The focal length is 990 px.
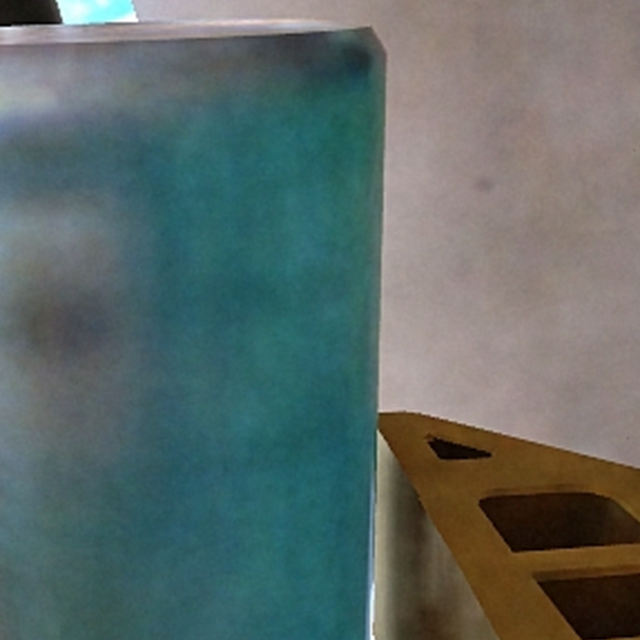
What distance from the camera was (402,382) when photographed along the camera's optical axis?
0.645 m

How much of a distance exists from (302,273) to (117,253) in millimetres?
13

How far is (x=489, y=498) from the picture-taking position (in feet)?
0.261

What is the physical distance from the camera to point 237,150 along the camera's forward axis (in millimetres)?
64

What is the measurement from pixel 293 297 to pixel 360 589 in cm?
2.9

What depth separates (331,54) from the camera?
0.067 m

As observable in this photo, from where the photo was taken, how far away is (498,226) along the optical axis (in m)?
0.603

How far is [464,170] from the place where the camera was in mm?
598

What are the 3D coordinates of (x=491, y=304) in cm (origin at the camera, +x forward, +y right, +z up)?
(61.7, 10.2, 0.9)

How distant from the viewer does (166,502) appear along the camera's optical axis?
0.227 ft

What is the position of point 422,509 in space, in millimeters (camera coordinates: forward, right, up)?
(77, 8, -15)

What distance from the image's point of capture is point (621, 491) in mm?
80

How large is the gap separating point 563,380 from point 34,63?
0.586m

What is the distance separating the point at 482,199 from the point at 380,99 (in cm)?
53.8

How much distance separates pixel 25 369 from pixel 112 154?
0.016 meters

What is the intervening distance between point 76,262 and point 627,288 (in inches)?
22.31

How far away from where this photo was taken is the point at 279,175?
66mm

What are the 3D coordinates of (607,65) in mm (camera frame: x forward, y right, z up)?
(565, 155, 139)
